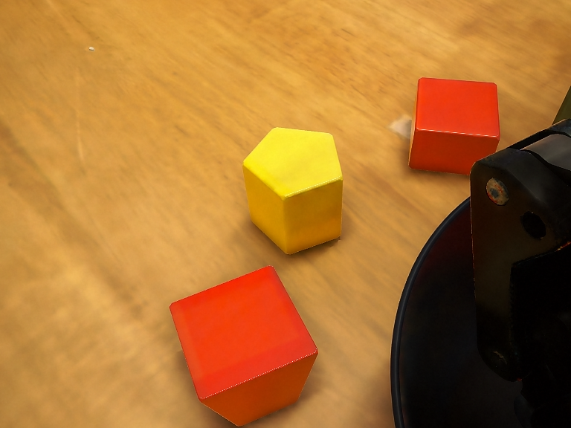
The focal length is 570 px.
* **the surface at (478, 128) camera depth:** 25.4 cm
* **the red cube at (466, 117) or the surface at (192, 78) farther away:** The surface at (192, 78)
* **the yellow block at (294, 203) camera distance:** 22.1 cm
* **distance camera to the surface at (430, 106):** 26.4 cm
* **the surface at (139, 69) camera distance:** 33.1 cm
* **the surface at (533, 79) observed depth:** 31.3 cm
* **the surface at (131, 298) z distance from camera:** 23.8 cm
